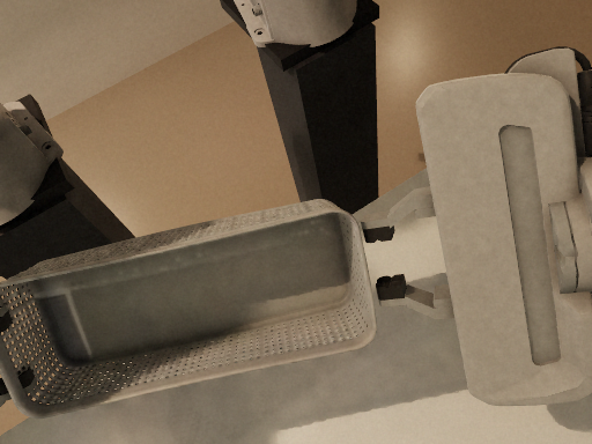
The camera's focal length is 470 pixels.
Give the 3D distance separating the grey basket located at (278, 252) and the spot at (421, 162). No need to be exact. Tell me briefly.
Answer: Roughly 1.2 meters in a straight line.
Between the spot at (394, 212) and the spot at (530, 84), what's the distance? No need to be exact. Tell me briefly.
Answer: Close to 0.1 meters.
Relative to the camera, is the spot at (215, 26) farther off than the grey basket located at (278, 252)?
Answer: yes
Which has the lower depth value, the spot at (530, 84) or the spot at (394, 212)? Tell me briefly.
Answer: Should be the spot at (530, 84).
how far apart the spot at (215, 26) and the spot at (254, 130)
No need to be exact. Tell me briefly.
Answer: 0.6 meters
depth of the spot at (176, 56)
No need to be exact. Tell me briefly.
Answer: Somewhere near 1.9 meters.
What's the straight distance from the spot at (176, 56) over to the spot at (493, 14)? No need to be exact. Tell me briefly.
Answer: It's about 1.3 meters.
